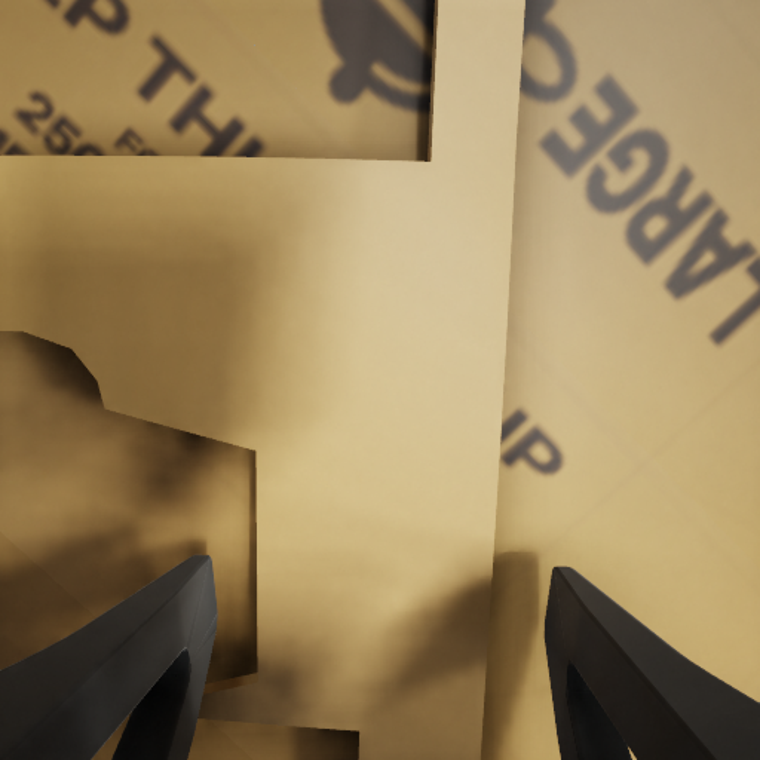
How far is point column 444, row 214 from my fingertips? Report lengths in centimetres.
6.1

Point column 612, row 11, relative to the gripper: left side or right side?
right

What direction, left or right, puts the gripper in line with point column 686, row 610?
right

